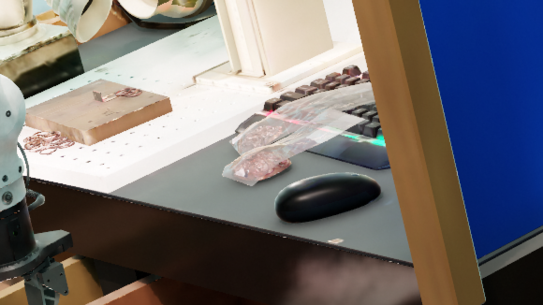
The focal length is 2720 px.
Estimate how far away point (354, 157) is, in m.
2.68
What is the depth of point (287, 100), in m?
2.86
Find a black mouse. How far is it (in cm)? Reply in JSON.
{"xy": [314, 194], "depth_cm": 254.3}
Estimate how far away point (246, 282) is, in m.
2.63
